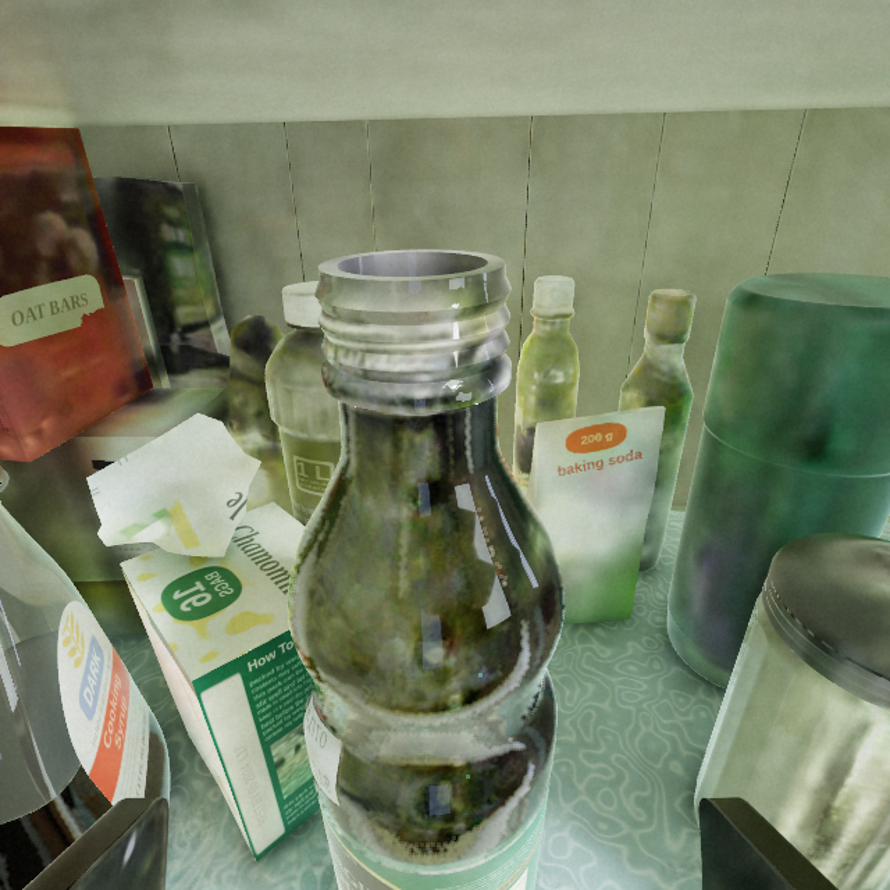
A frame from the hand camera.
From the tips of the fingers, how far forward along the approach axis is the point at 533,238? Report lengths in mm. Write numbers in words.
two hundred forty-eight millimetres
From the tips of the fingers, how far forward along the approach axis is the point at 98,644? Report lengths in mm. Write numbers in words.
one hundred eighteen millimetres
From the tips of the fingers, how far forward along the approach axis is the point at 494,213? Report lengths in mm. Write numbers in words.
two hundred forty-three millimetres
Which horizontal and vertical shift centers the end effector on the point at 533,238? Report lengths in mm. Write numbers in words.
right: sixty-one millimetres; up: two hundred thirty-six millimetres
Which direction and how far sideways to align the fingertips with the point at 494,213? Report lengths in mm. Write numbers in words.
right: thirty-five millimetres
